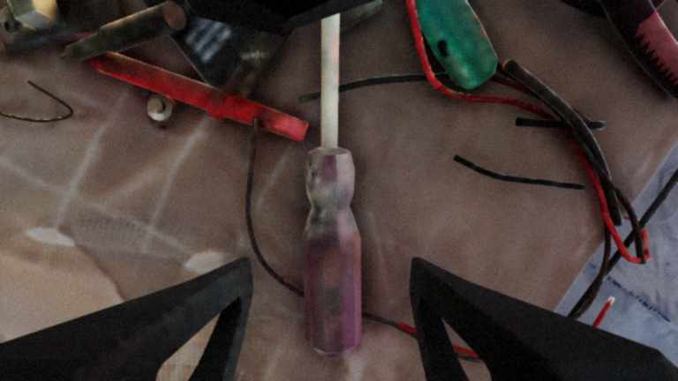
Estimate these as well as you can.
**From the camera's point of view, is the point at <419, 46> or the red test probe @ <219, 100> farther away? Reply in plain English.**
Of the two, the red test probe @ <219, 100> and the point at <419, 46>, the farther is the red test probe @ <219, 100>.

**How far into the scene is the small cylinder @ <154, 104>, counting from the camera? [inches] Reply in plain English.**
The small cylinder @ <154, 104> is at a depth of 5.6 in.

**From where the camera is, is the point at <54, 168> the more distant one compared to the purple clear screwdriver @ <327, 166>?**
Yes

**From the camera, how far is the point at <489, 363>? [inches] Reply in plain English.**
The point at <489, 363> sits 2.6 in from the camera.

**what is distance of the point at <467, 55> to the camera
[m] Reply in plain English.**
Seen from the camera, the point at <467, 55> lies at a depth of 0.130 m.

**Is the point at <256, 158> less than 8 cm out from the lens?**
No

